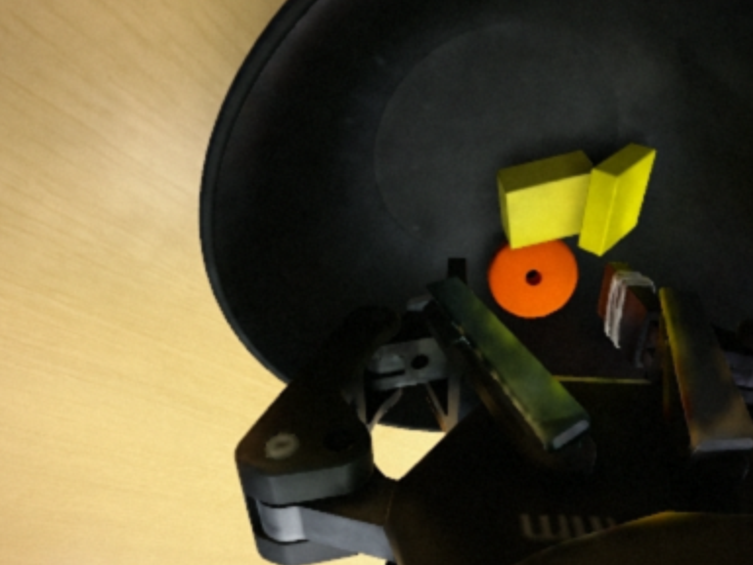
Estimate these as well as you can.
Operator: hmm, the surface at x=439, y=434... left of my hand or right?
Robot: left
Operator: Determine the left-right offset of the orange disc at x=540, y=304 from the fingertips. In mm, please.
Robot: right 6
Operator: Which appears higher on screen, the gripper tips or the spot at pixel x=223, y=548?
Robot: the gripper tips
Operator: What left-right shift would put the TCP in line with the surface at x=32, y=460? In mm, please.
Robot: left 287
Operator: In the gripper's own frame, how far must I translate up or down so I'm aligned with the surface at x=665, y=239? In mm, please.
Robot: up 14
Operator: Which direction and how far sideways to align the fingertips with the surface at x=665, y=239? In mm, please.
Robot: right 52
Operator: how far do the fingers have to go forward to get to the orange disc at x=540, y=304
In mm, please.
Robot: 9
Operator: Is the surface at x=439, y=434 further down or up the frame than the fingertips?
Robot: down
